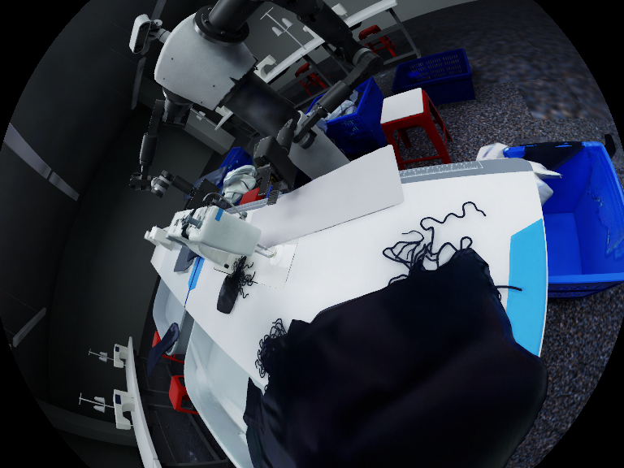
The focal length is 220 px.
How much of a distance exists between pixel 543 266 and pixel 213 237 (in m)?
0.573

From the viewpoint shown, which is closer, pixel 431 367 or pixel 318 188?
pixel 431 367

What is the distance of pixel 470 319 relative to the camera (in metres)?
0.228

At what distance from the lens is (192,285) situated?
0.947 m

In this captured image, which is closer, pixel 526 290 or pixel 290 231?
pixel 526 290

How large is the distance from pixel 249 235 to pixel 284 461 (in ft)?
1.742

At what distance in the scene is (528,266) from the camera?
199mm

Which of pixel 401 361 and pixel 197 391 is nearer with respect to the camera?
pixel 401 361

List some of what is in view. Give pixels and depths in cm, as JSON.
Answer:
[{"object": "sewing machine", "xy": [210, 233], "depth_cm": 42.0}]

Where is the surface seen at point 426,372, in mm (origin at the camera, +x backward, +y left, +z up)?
(-220, -147, -177)

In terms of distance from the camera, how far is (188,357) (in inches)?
30.05

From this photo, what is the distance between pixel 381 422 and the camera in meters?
0.206

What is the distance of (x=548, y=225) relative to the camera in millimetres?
614

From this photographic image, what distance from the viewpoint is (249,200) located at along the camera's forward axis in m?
1.626

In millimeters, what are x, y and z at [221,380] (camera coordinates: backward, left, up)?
(-724, 373, -604)

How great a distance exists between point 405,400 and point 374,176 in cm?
41.9

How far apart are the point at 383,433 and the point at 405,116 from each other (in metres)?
1.142

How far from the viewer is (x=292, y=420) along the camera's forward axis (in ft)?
1.044
